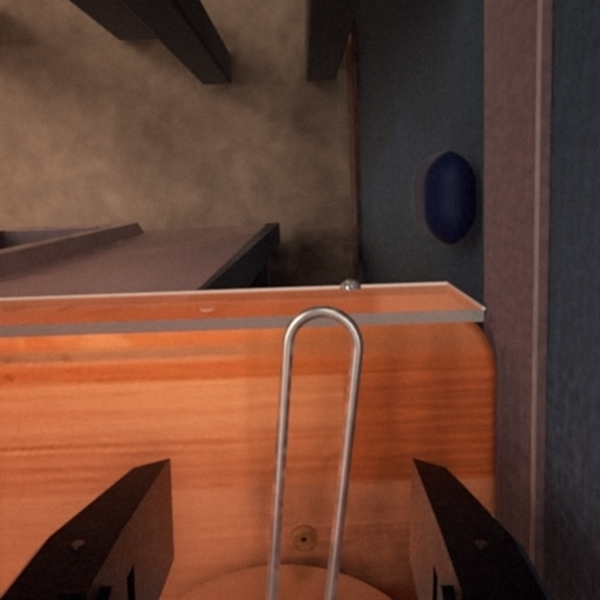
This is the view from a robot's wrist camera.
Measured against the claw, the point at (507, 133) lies right.
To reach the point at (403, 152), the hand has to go right.
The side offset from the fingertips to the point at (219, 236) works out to 7 cm left.
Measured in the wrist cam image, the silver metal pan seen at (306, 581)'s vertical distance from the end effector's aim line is 3 cm down.
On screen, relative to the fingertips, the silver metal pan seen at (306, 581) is lower.
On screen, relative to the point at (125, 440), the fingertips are lower.
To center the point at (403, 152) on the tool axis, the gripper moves 5 cm right and 9 cm up.
